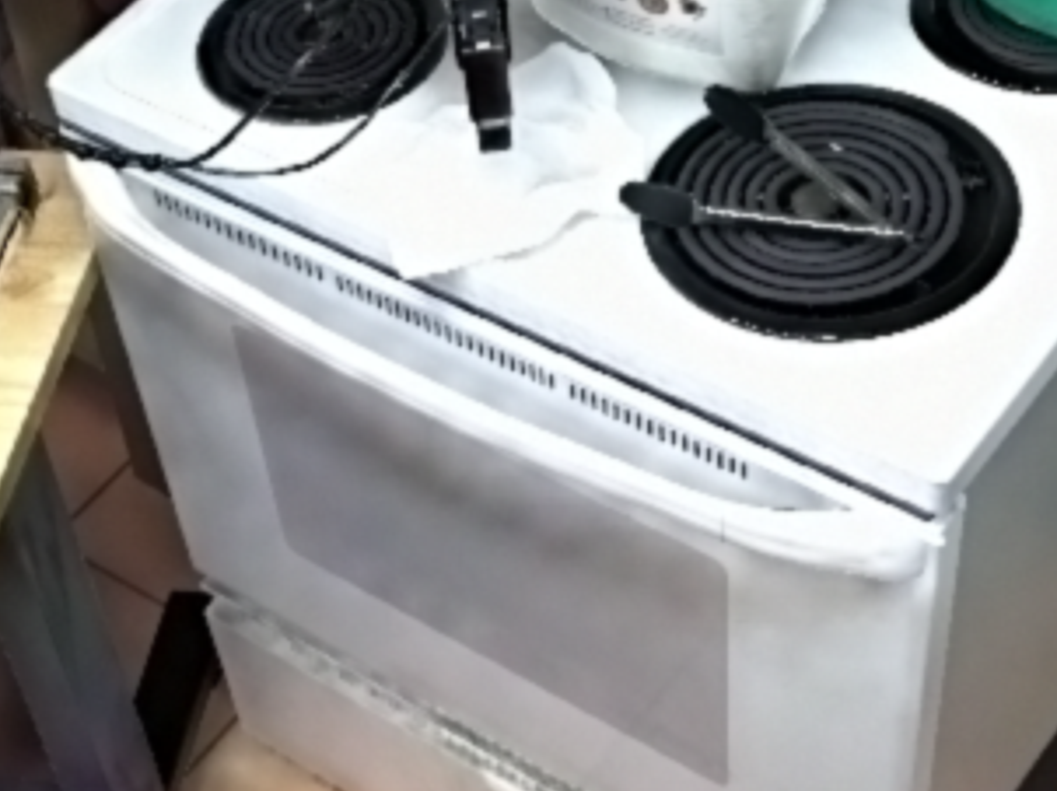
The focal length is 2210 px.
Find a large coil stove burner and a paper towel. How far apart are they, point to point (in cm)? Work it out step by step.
Large coil stove burner: pixel (831, 260), depth: about 142.7 cm
Paper towel: pixel (551, 180), depth: about 150.9 cm
Gap across the image: about 18.5 cm
Depth gap = 150.9 - 142.7 = 8.2 cm
Distance = sqrt(gap across the image^2 + depth gap^2) = sqrt(18.5^2 + 8.2^2) = 20.2 cm
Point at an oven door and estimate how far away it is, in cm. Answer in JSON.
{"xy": [579, 596], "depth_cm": 168.5}
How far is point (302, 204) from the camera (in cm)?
155.2
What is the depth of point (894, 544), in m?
1.360
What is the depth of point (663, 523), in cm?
153.8
